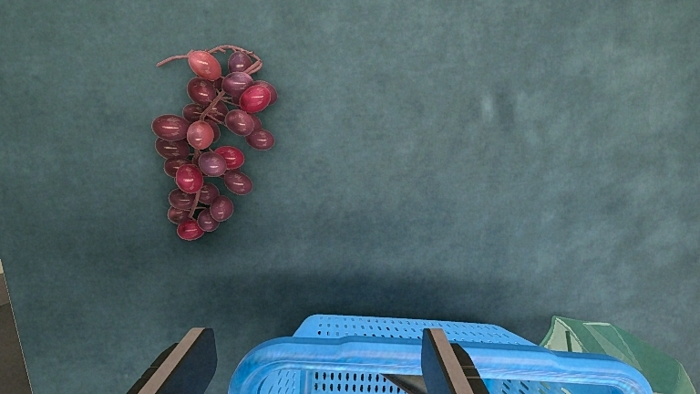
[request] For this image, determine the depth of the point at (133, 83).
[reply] 226 millimetres from the camera.
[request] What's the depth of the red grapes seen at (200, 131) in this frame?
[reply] The camera is 193 millimetres from the red grapes seen at (200, 131).
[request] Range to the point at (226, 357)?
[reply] I'd say 259 millimetres.
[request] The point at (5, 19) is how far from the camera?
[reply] The camera is 217 millimetres from the point at (5, 19).
